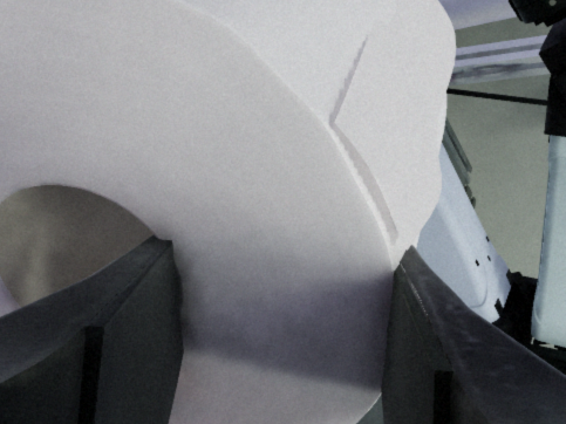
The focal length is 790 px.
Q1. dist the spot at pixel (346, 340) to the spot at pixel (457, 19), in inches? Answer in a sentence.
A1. The spot at pixel (457, 19) lies at a distance from the spot at pixel (346, 340) of about 33.8in.

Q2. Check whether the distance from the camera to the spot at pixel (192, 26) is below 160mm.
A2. yes

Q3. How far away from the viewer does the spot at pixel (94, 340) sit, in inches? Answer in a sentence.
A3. Relative to the camera, the spot at pixel (94, 340) sits at a depth of 3.6in.

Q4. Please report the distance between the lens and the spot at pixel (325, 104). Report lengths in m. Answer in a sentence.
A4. The spot at pixel (325, 104) lies at roughly 0.118m from the camera.

